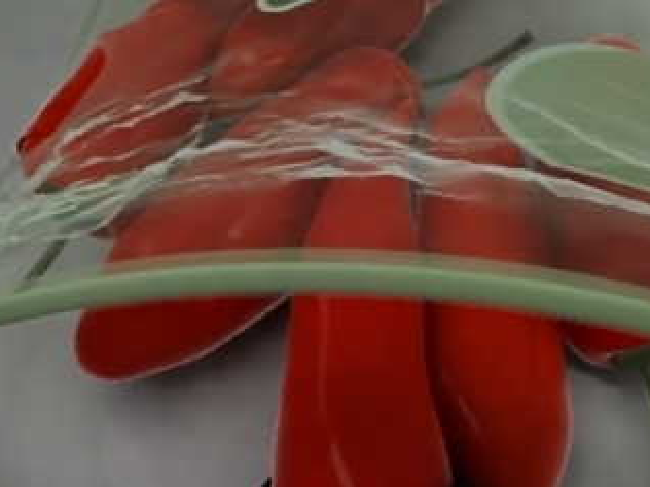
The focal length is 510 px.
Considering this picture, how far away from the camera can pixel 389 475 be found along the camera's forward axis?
80mm

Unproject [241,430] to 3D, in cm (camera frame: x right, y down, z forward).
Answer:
(-2.3, 5.3, 14.3)

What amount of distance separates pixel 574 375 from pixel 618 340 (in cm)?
3.2

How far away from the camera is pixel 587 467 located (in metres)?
0.132

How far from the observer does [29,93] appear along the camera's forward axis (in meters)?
0.211

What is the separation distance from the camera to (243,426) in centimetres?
14.3

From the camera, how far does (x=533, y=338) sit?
11.2 cm

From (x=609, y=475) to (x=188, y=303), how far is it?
117mm

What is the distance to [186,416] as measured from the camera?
0.477 ft

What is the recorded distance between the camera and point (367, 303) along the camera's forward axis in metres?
0.094

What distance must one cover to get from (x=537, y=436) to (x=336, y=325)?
47mm

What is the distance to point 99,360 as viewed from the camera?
0.397ft

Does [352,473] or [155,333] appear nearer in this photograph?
[352,473]

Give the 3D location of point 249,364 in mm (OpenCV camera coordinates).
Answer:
(-22, 36, 151)

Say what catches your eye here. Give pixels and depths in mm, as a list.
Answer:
- red pepper [60, 109]: 135 mm
